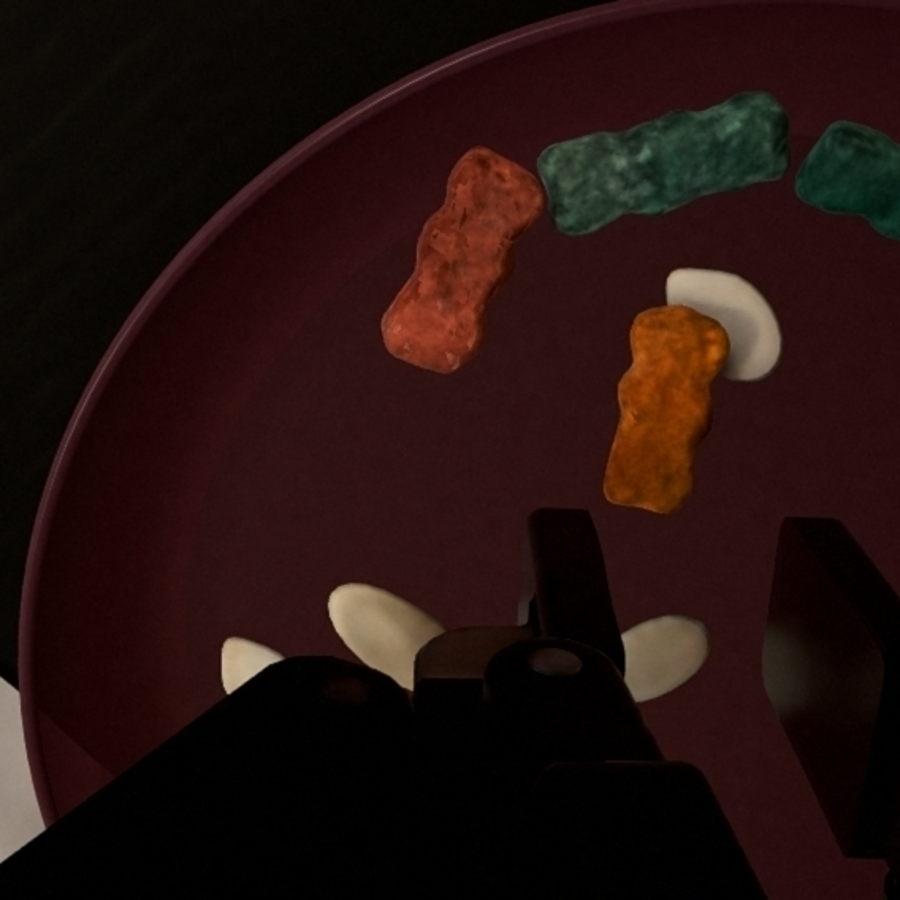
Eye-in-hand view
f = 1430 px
Prompt: Say how far the tool tip is from the red gummy candy. No need to be exact.
Response: 5 cm

Prompt: Say how far the tool tip is from point (113, 26). No need to be exact.
Response: 10 cm

Prompt: Say how far the tool tip is from the orange sweet at (686, 349). No need to be exact.
Response: 3 cm

Prompt: Say how far the tool tip is from the green sweet at (713, 159). No need to be exact.
Response: 5 cm

